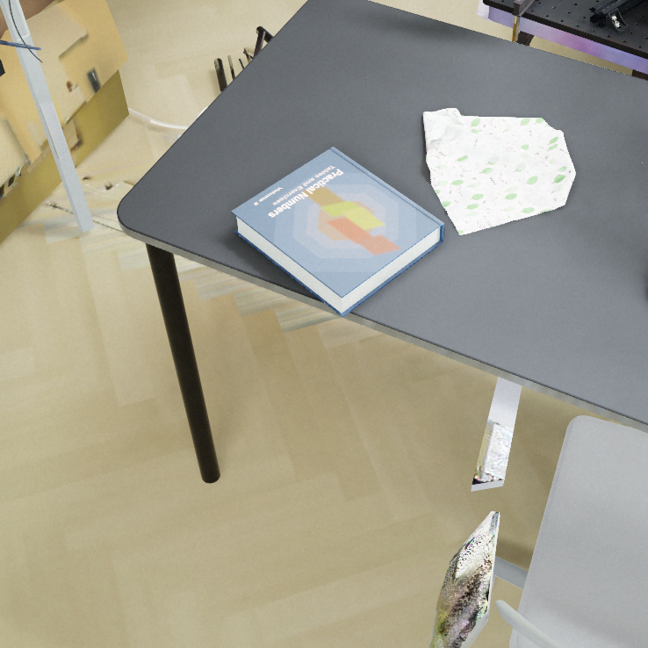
[request] Do you know how wide the white towel at (471, 159) is?
[reply] 0.8 feet
[request] Quick one: is the blue book at (317, 215) under 0.4 feet wide? Return a boolean.
[reply] false
[request] Say which is nearer to the lens: the blue book at (317, 215) or the grey chair at (504, 608).
[reply] the grey chair
[request] Between the white towel at (471, 159) and the grey chair at (504, 608), how far is it?
[reply] 2.5 feet
[request] how far away is the white towel at (471, 159) from the camera in this shot
[reply] 5.6 feet
